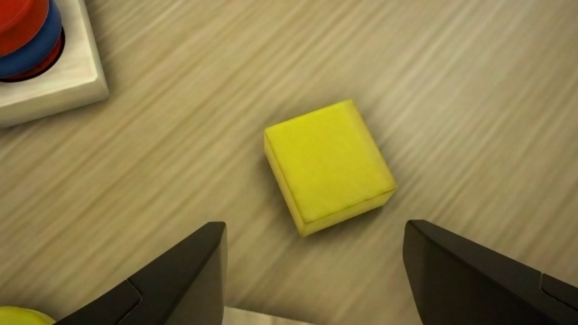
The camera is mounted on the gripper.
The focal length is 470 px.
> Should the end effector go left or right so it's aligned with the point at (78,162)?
Hmm, left.
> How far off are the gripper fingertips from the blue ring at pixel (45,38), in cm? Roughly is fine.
Estimated at 11 centimeters.
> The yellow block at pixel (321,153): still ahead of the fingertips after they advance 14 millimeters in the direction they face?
Yep.
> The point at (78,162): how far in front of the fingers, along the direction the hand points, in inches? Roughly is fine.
2 inches ahead.
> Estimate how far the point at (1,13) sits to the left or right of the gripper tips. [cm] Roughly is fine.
Best guess: 9 centimeters left.
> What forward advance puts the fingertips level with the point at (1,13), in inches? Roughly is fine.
Still 2 inches.
